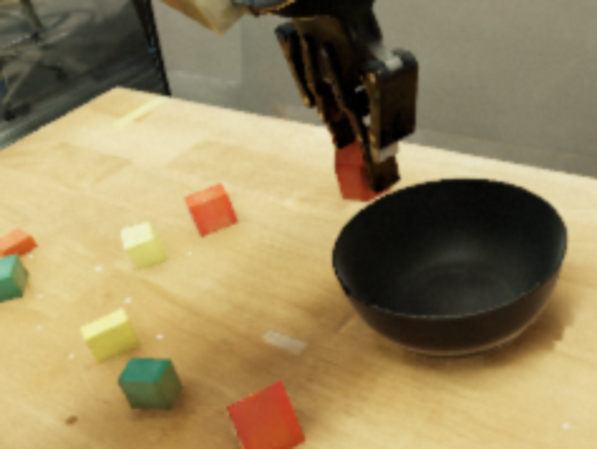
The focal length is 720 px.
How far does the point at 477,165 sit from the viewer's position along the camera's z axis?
72.1cm

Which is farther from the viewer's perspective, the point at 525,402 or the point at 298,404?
the point at 298,404

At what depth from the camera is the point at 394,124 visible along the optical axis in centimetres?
43.0

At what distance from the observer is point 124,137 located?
96.7 centimetres

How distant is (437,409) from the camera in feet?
1.551

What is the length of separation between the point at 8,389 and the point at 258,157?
37.4 cm

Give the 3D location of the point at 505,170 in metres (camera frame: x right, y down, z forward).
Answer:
(0.206, -0.053, 0.702)

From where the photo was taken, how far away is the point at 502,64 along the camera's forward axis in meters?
0.997

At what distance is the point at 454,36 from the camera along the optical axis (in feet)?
3.388

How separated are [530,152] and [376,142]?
0.667 meters

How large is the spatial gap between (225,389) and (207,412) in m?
0.023

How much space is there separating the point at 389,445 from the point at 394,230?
0.644ft

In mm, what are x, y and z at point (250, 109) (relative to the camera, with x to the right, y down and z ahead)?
(-92, -227, 1473)

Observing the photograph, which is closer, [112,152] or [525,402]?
[525,402]

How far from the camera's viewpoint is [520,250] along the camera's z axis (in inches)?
22.06

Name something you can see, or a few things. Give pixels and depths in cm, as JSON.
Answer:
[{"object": "red triangular block", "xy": [265, 425], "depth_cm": 47.0}, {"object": "black bowl", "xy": [512, 243], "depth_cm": 56.7}]

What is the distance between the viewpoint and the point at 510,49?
38.47 inches

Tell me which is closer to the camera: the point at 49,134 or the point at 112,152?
the point at 112,152
